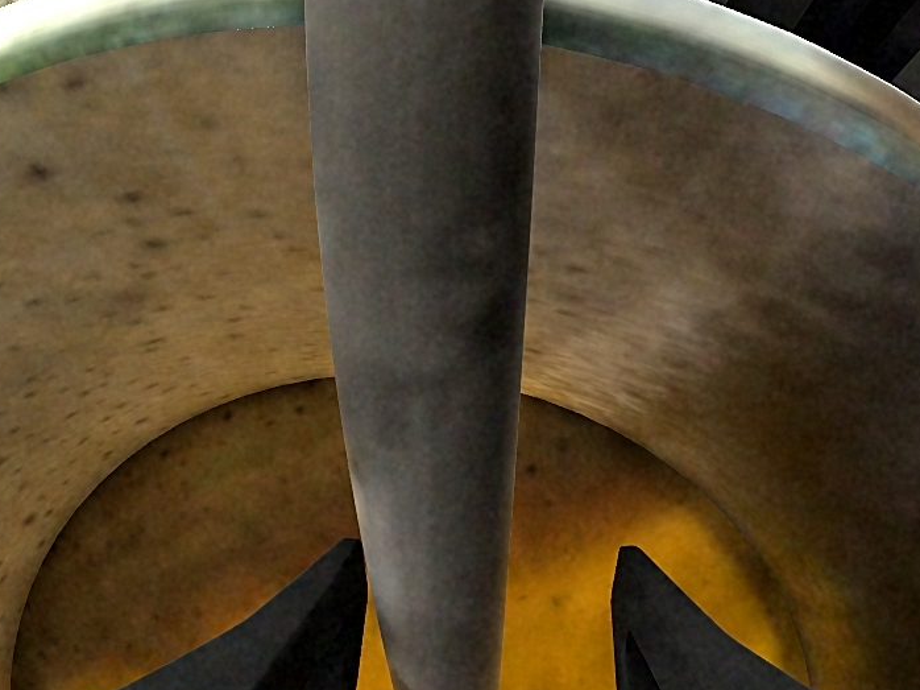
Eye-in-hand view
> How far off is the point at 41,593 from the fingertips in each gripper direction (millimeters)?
From the current fingertip position, the point at 41,593 is reached by moving 194 mm left, 110 mm down and 62 mm forward.
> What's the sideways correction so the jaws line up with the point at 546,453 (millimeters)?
Measured left/right from the fingertips, the point at 546,453 sits 18 mm right.
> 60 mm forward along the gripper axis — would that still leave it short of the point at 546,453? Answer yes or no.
yes
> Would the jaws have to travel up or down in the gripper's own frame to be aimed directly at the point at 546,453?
To aim directly at the point at 546,453, the end effector must shift, in its own frame, down.
